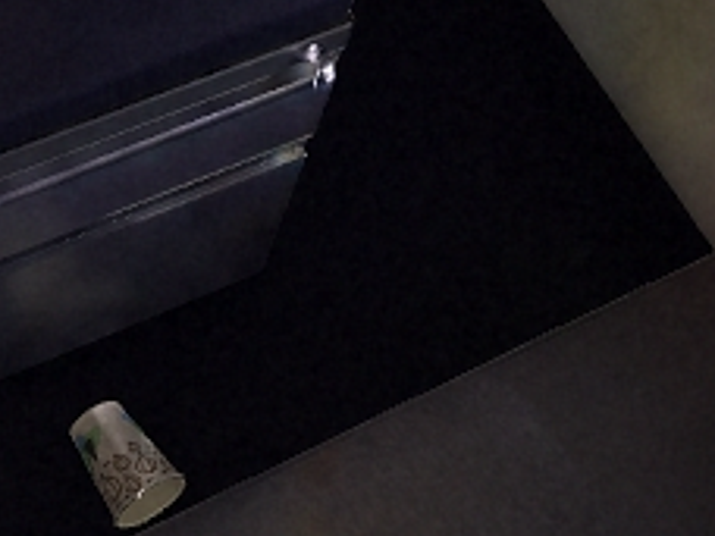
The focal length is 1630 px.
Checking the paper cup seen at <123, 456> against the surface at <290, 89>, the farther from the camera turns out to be the paper cup seen at <123, 456>.
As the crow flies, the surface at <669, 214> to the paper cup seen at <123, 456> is 0.7 metres.
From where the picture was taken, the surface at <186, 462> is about 1.8 metres away.
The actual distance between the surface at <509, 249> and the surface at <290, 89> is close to 0.6 metres.
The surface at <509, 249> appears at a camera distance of 1.9 metres.
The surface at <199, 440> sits 1.8 metres from the camera.
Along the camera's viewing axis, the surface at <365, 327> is 1.9 metres out.
